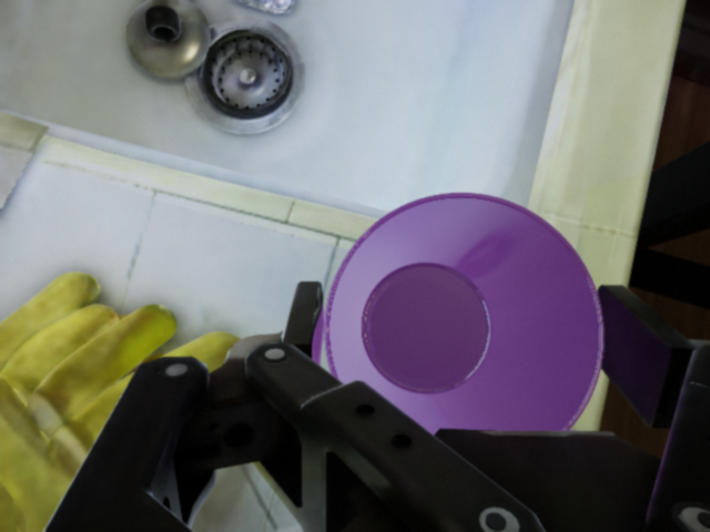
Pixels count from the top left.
- Which one's nearer, the metal lid located at <160, 50> or the point at <107, 426>?
- the point at <107, 426>
- quick check: the point at <149, 366> or the drain basket located at <233, 73> closer to cam?
- the point at <149, 366>
- Is the camera closer to the point at <477, 26> than to the point at <564, 91>? Write 1 for yes and 0 for no.
- 0
- What depth would a depth sensor at the camera report for the point at <0, 165>?
- 316 millimetres
- How far from the camera would you say the point at <625, 187> is?
- 314 millimetres
- If you stretched a string from the drain basket located at <233, 73> straight to the point at <0, 165>, how long would it be?
- 273 millimetres
- How far does the metal lid located at <160, 50> sit from the point at <625, 187>?
- 405 millimetres
